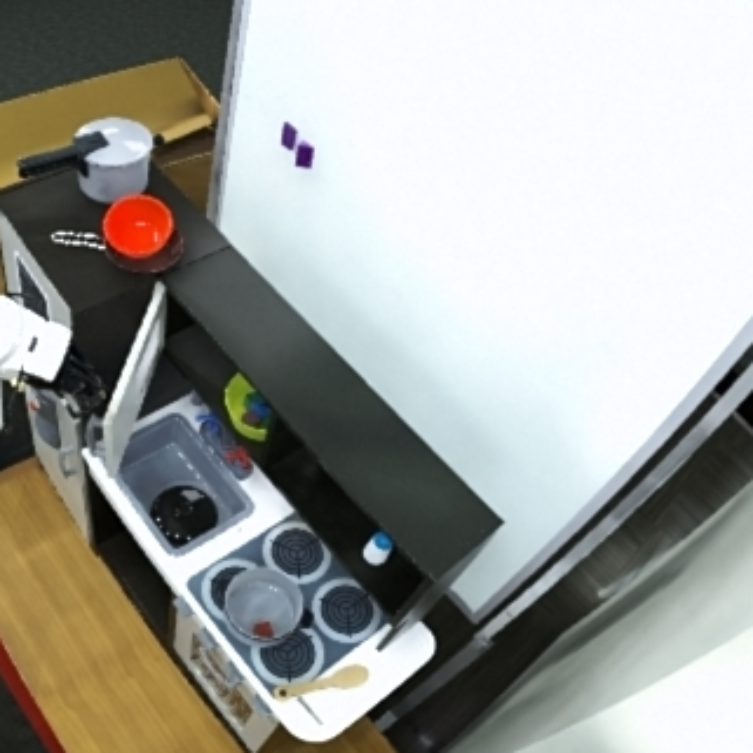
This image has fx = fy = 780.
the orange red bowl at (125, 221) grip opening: 0.098 m
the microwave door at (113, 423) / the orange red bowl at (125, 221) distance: 0.345 m
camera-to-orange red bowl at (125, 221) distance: 1.195 m
